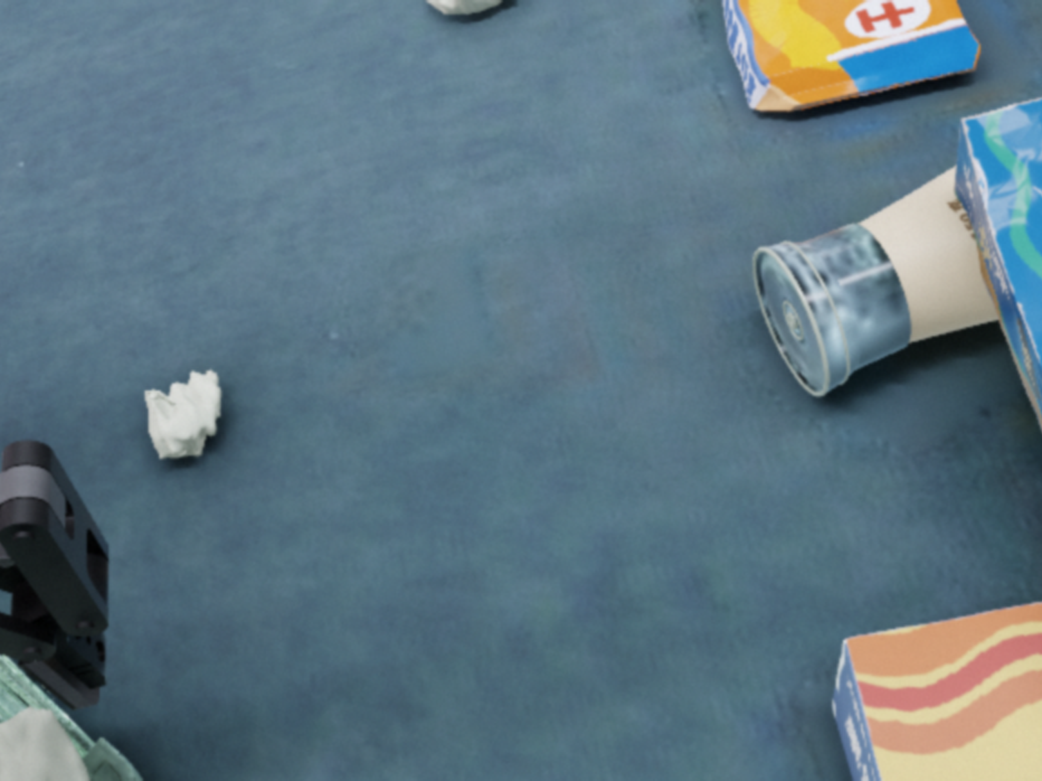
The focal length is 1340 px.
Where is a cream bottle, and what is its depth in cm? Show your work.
Position in the image: (905, 228)
Opposite edges: (907, 195), (947, 332)
Apparent size = √((947 - 907)² + (332 - 195)²) = 143 px
Actual size ≈ 5.1 cm
Distance from the camera = focal length × actual size / apparent size = 1340 × 5.1 / 143 = 47.8 cm
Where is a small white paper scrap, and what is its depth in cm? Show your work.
Position in the image: (190, 423)
Opposite edges: (181, 383), (189, 455)
Apparent size = √((189 - 181)² + (455 - 383)²) = 72 px
Actual size ≈ 2.9 cm
Distance from the camera = focal length × actual size / apparent size = 1340 × 2.9 / 72 = 54.0 cm
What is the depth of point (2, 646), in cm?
36.0
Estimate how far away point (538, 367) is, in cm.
53.1
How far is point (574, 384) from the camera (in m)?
0.523
